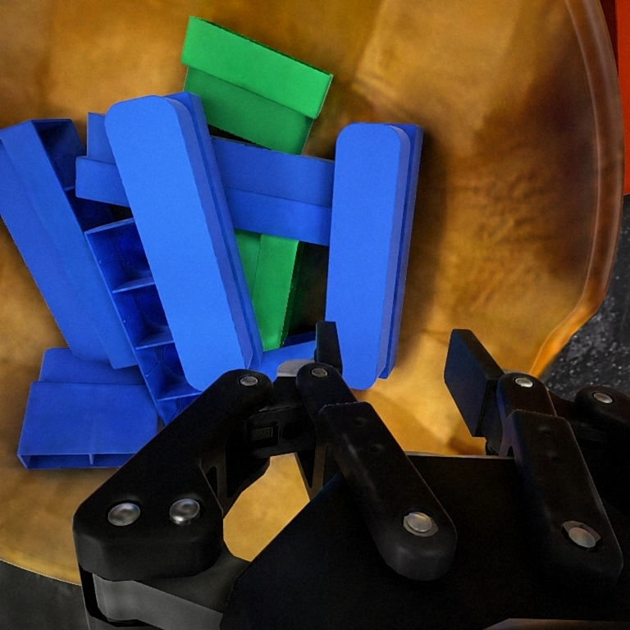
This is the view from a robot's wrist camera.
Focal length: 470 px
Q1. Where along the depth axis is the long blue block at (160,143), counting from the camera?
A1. about 17.7 centimetres

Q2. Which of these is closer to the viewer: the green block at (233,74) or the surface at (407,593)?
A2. the surface at (407,593)

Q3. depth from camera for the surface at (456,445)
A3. about 22.4 centimetres

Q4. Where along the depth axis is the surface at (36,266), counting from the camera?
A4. about 23.7 centimetres

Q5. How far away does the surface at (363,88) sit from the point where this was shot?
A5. about 22.7 centimetres

